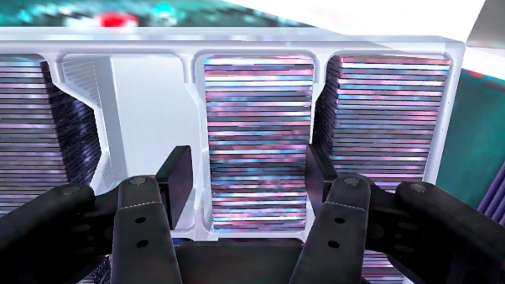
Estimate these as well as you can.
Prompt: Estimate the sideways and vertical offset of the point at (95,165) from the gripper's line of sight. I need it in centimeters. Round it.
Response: left: 9 centimeters / down: 1 centimeter

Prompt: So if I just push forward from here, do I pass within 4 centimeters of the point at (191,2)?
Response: no

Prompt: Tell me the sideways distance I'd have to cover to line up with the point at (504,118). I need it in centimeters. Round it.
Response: right: 16 centimeters

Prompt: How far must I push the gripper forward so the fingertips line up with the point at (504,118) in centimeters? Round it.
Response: 5 centimeters

